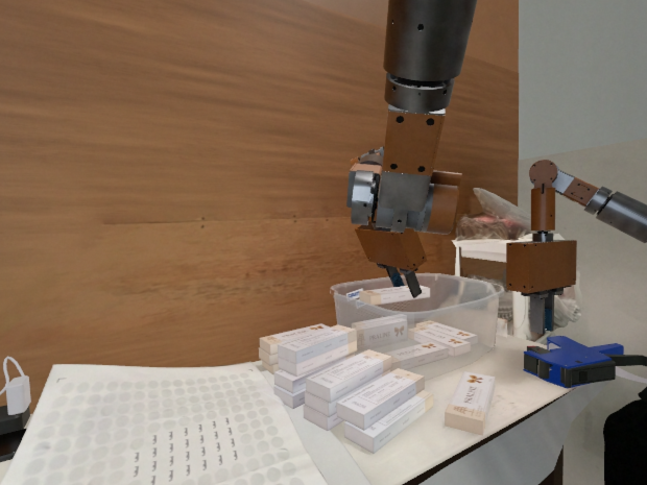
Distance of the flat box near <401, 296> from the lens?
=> about 74.3 centimeters
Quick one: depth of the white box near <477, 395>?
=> about 53.2 centimeters
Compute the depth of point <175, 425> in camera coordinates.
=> about 52.2 centimeters
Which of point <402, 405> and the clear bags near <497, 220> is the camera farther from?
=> the clear bags near <497, 220>
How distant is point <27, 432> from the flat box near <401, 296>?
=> about 63.2 centimeters
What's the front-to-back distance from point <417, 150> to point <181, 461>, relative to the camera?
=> about 12.7 centimeters
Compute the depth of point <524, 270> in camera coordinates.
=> about 58.6 centimeters
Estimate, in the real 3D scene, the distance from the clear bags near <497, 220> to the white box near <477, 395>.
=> about 59.6 centimeters
